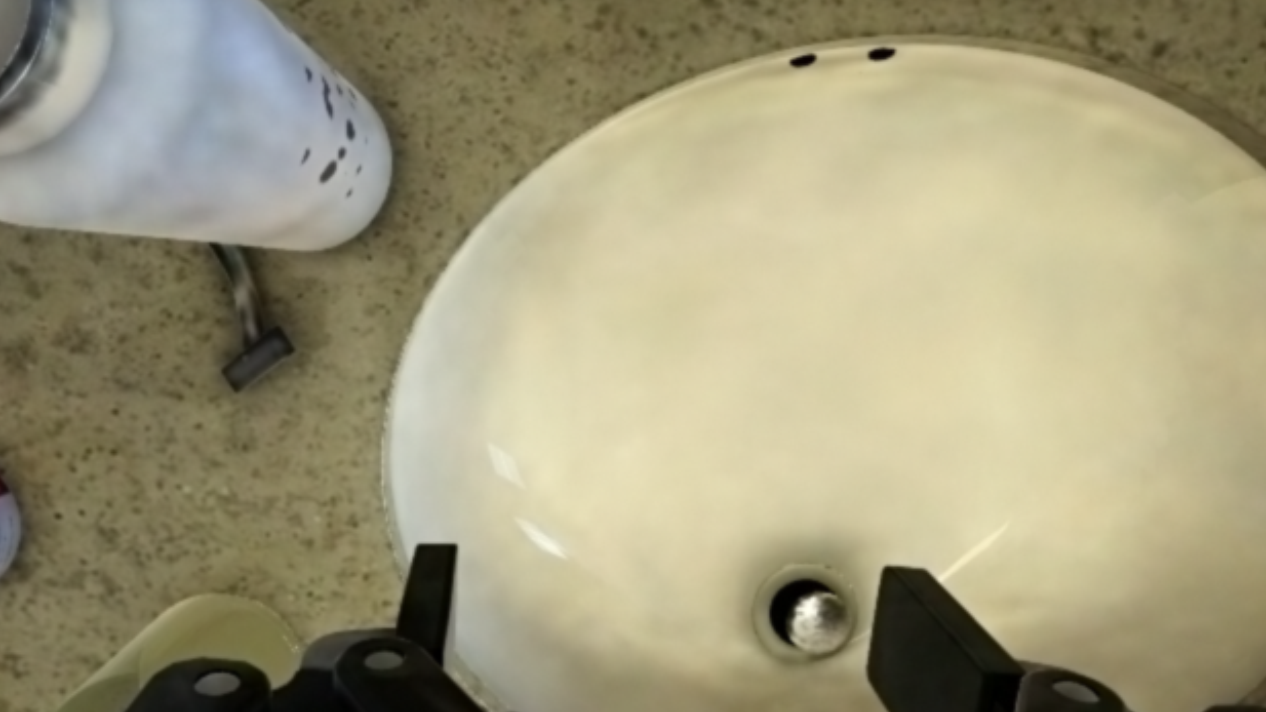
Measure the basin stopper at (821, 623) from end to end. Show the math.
Real size: about 3.7 cm
Endpoints: (785, 623), (851, 623)
Size in the image = 851 - 785 = 66 px
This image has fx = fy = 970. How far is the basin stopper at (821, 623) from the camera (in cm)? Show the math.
Depth = focal length * real size / size in the image = 970 * 3.7 / 66 = 54.4 cm
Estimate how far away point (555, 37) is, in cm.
39.3
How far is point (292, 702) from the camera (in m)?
0.118
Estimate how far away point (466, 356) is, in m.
0.493
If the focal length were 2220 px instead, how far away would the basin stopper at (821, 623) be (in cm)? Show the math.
Depth = focal length * real size / size in the image = 2220 * 3.7 / 66 = 124.5 cm
